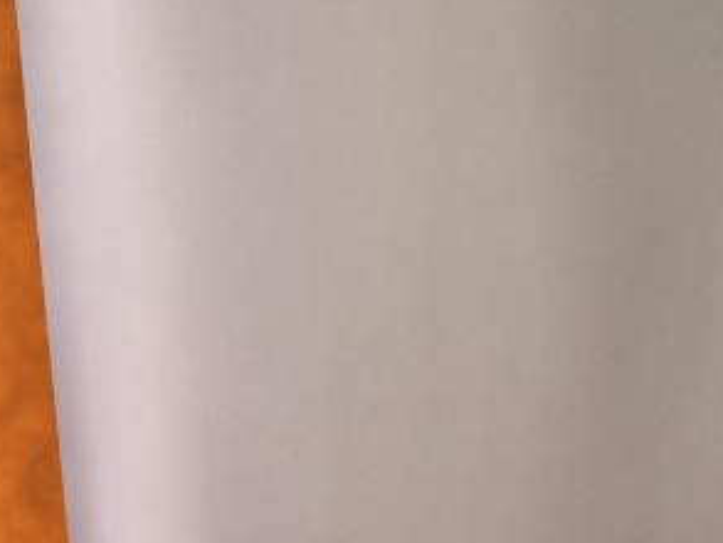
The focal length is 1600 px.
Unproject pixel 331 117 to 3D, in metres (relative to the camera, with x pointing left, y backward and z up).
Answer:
(0.001, -0.062, 0.006)

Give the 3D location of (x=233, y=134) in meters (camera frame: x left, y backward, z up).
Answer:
(0.005, -0.062, 0.005)

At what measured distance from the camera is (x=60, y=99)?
6.2 cm

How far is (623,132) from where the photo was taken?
0.063m

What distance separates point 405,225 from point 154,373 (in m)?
0.012

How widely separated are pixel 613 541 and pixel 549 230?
0.013m

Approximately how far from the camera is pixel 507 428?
0.065 meters

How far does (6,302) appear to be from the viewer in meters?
0.093

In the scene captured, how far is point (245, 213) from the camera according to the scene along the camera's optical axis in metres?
0.063

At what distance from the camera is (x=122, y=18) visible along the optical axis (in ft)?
0.201

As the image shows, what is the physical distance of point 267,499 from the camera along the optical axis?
2.57 inches

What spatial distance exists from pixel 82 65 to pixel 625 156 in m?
0.021

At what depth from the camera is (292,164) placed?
62 millimetres

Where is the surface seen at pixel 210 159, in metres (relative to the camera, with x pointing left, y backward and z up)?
(0.006, -0.062, 0.004)

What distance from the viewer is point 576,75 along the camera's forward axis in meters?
0.062
